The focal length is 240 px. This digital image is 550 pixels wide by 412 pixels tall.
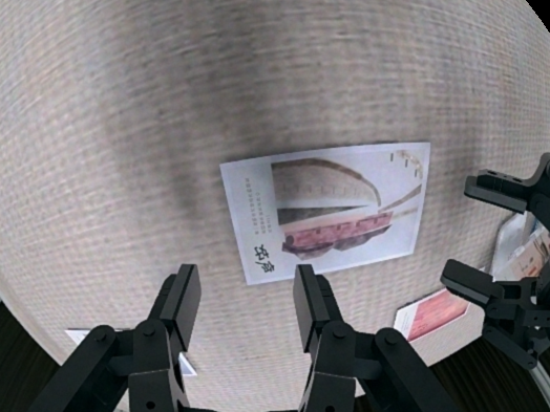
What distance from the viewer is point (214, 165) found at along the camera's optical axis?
0.441 feet

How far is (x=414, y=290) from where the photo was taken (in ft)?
0.673

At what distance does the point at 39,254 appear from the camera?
0.446 feet

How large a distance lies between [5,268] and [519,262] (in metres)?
0.564

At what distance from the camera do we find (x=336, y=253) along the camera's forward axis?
16.6 cm

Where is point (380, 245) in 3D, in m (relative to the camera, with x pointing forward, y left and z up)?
(0.170, -0.080, -0.029)

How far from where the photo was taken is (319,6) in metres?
0.105

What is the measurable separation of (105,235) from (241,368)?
0.645 ft

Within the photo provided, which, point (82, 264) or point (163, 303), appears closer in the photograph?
point (163, 303)

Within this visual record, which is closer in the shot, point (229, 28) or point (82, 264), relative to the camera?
point (229, 28)

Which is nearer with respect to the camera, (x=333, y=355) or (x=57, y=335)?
(x=333, y=355)

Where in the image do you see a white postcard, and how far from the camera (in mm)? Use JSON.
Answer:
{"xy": [333, 198], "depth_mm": 149}

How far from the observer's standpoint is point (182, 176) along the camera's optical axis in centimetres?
13.4

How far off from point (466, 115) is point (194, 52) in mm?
196

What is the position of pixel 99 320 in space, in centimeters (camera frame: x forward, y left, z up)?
(17.1, 16.9, -11.0)

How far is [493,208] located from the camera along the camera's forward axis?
0.182 metres

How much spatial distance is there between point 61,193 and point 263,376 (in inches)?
10.87

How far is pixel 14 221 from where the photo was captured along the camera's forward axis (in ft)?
0.394
